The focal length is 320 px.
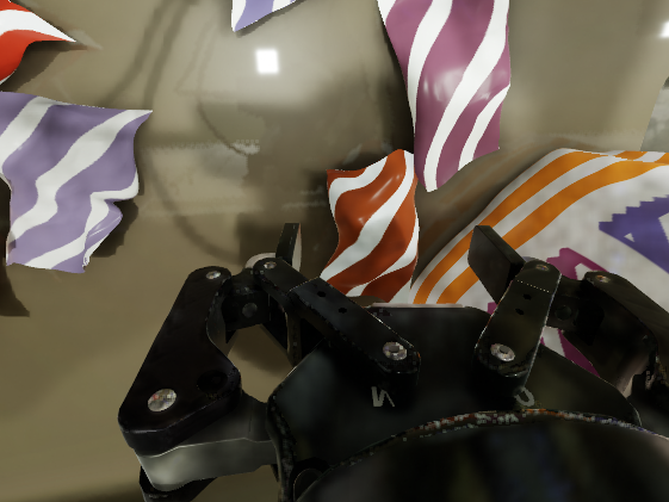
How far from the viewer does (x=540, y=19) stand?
194 mm

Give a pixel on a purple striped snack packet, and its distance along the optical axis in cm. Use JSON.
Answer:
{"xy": [26, 134], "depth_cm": 13.9}

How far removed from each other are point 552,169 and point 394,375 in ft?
0.728

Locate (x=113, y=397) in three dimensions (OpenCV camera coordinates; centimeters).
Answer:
(-17.5, 11.5, 26.9)

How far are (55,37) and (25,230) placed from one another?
10.3 centimetres

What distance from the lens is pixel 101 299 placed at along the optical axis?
0.231 meters

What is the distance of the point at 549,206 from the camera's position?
20.4 centimetres

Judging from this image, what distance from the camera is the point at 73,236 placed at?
182 millimetres

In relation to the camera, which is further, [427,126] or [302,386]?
[427,126]

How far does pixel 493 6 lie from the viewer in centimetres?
17.3

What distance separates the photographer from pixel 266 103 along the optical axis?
0.629ft

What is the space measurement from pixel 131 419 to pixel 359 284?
0.157 meters

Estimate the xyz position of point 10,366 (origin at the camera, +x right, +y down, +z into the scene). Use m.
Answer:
(-0.232, 0.082, 0.243)

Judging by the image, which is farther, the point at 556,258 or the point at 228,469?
the point at 556,258

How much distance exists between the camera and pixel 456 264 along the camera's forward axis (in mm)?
231

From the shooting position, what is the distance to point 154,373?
0.075 m

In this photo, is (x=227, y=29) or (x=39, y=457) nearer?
(x=227, y=29)

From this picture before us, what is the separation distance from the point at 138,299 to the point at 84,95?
0.134 meters
